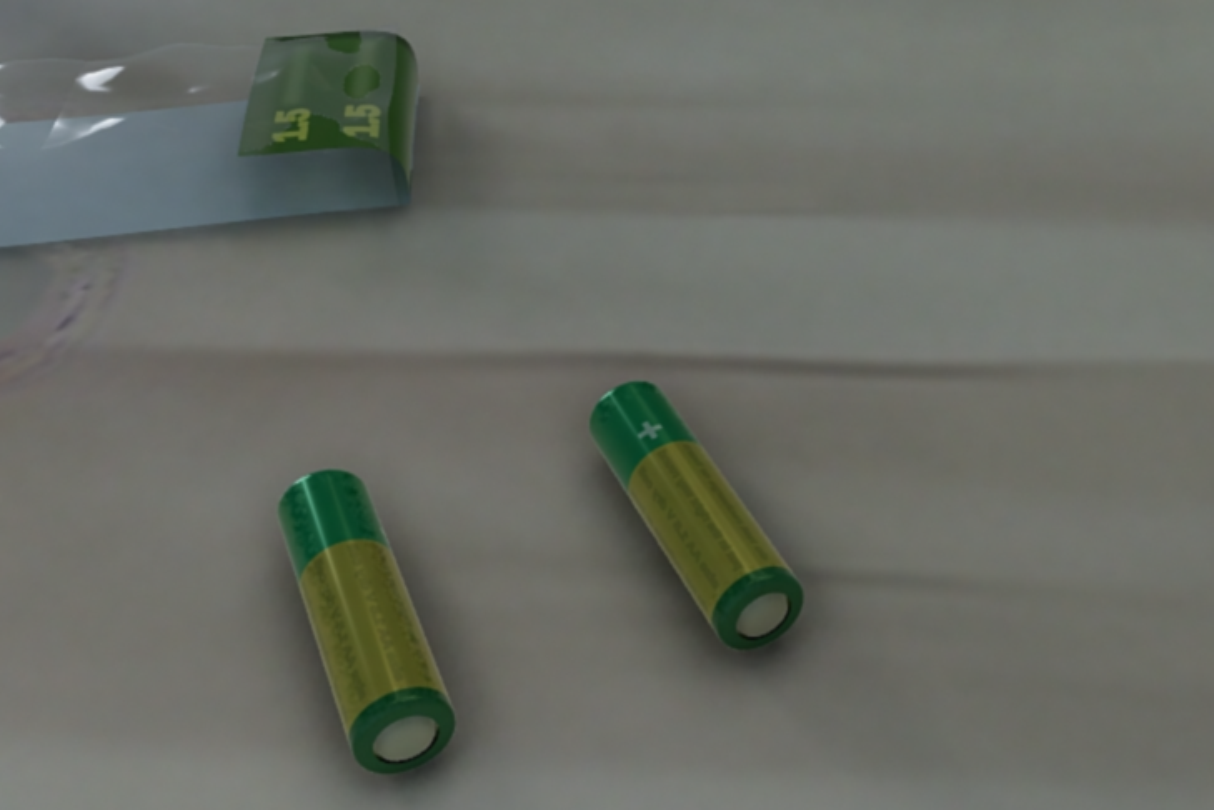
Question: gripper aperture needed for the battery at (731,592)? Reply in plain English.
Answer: About 1.3 cm, judging by the image.

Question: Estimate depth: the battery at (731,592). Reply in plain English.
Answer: About 21.5 cm.

